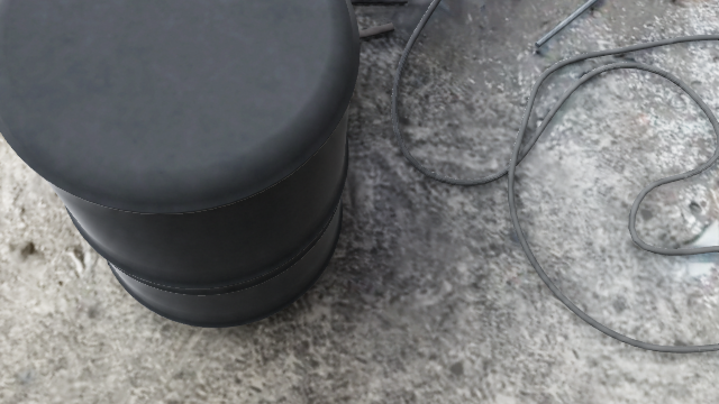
(1) What is the distance between the camera and the dark power cord seen at [660, 182]?
Solution: Approx. 62.6 centimetres
(2) What is the distance between the camera and point [54, 383]?
Solution: Approx. 55.1 centimetres
(3) What is the distance between the camera and point [607, 396]?
Solution: Approx. 56.7 centimetres
(4) What is the distance between the camera and point [718, 213]?
Solution: Approx. 62.8 centimetres
(5) What is the distance between the camera and point [502, 33]?
Solution: Approx. 66.9 centimetres
(6) What is the distance between the camera and point [197, 367]?
Solution: Approx. 55.8 centimetres
(7) Can you estimate how far point [502, 33] is from the dark power cord seen at [660, 182]?
Solution: Approx. 20.4 centimetres
